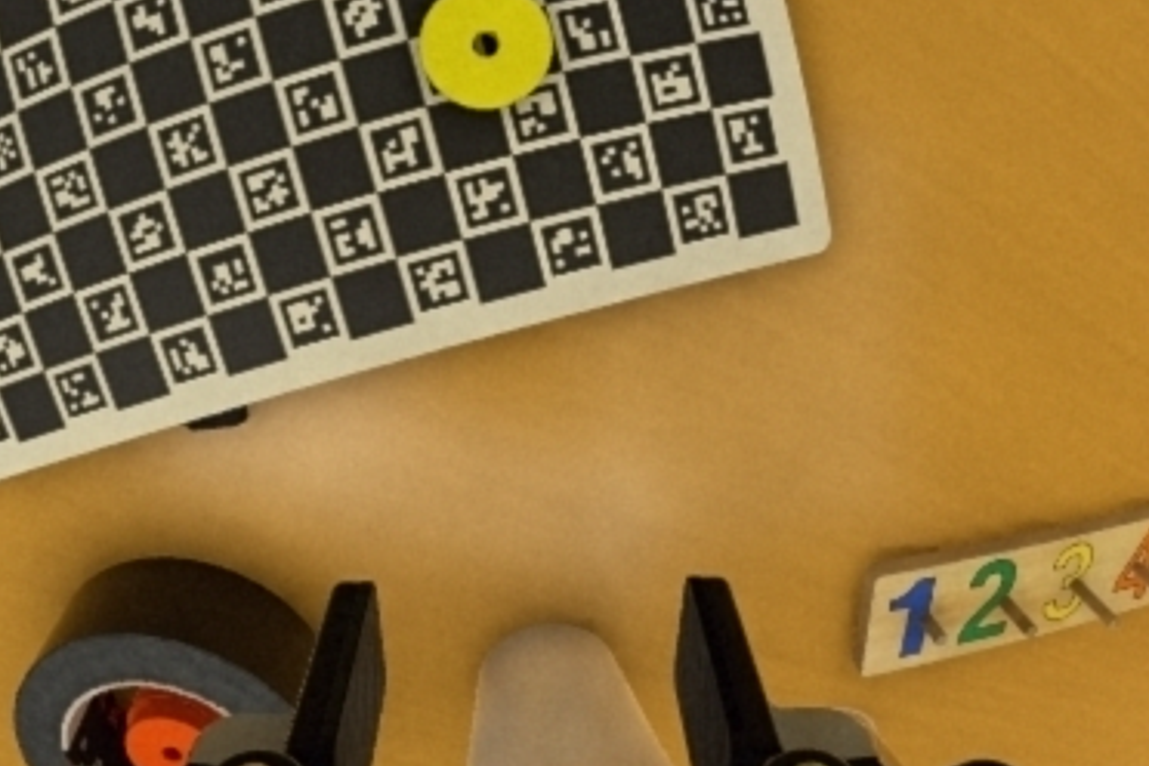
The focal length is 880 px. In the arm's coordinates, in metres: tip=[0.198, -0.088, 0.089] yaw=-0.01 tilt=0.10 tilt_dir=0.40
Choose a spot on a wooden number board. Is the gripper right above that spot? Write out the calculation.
Wooden number board: at (1008, 600)
Spot straight below the gripper: (483, 329)
Gap right in the image ≈ 0.216 m
Gap up in the image ≈ -0.114 m
Image right, in the arm's axes = (cos(yaw), sin(yaw)) = (cos(-0.01), sin(-0.01)) = (1.000, -0.010)
Image up, in the arm's axes = (-sin(yaw), cos(yaw)) = (0.010, 1.000)
Move = gap right × image right + gap up × image up = 0.216 × (1.000, -0.010) + (-0.114) × (0.010, 1.000) = (0.215, -0.116) m
Goal = tip + move = (0.198, -0.088) + (0.215, -0.116) = (0.413, -0.204) m
Length of the move = √(0.215² + (-0.116)²) = 0.244 m
Lined up (within 0.02 m)? 0.244 ≥ 0.02, so no
